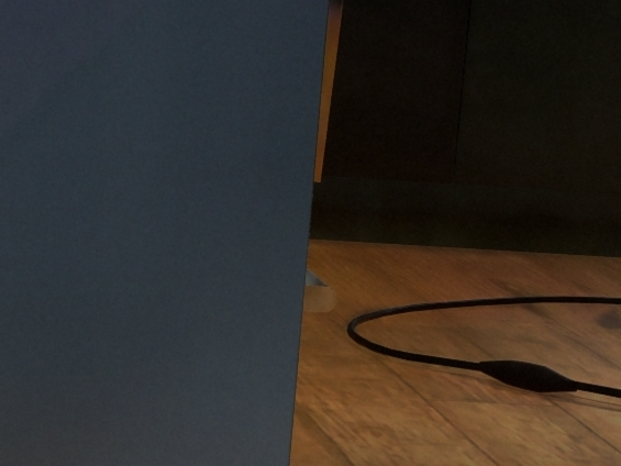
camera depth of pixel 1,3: 3.4 ft.
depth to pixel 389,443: 7.7 ft.
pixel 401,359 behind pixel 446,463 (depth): 1.6 ft.
